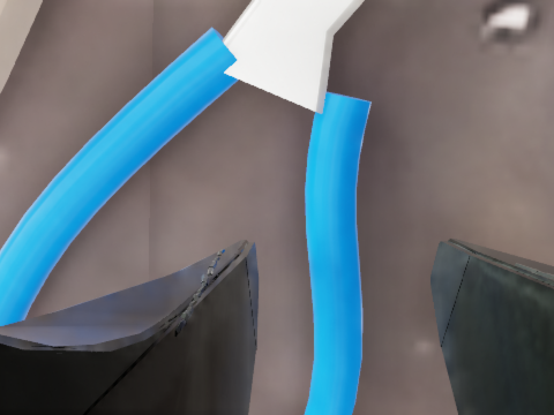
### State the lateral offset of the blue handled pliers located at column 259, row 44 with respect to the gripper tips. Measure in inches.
left: 0.6 inches

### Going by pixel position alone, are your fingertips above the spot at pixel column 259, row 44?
no

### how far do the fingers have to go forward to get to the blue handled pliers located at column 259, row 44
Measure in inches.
roughly 1.0 inches

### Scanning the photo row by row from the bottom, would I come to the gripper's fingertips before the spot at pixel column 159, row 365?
no

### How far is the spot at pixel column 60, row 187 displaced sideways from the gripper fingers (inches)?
left: 2.1 inches

